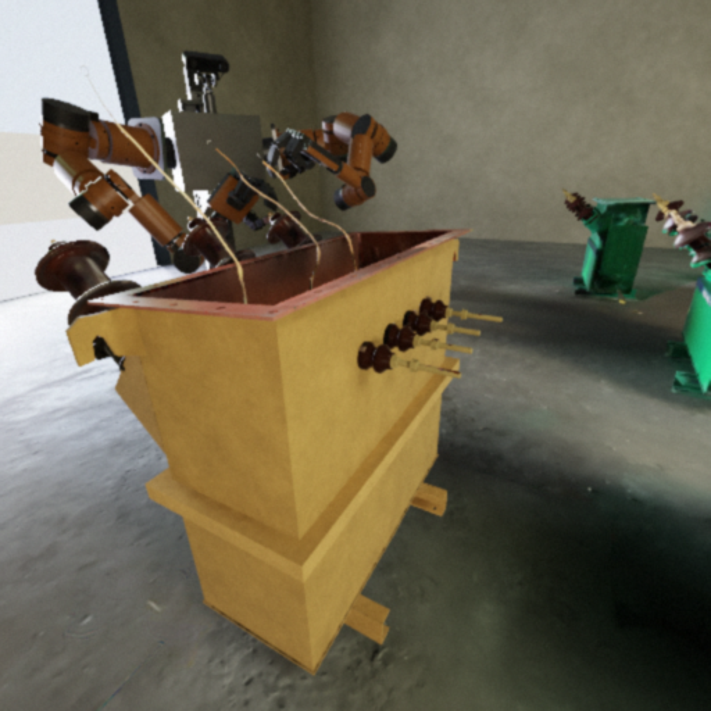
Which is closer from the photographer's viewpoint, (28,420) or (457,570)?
(457,570)

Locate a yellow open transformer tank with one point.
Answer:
[271, 417]

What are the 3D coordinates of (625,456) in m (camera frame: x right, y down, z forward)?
(0.999, 0.372, 1.471)

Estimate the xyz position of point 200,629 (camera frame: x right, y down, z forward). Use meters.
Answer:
(-0.363, 0.643, 0.933)

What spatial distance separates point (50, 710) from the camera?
798 mm

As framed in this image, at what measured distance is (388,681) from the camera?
32.72 inches

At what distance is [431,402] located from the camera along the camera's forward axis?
1047mm

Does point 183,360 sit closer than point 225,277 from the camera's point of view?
Yes

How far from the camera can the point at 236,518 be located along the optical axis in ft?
2.230

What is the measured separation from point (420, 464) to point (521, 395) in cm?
91.7

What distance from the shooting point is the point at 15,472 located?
1459 millimetres

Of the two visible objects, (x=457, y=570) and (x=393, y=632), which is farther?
(x=457, y=570)

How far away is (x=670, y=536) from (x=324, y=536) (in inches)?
43.36

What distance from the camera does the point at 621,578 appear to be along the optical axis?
103.0 centimetres

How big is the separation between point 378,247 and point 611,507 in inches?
42.86

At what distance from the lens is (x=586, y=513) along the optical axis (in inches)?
48.44

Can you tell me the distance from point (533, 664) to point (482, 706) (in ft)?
0.492

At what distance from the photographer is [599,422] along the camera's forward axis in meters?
1.670
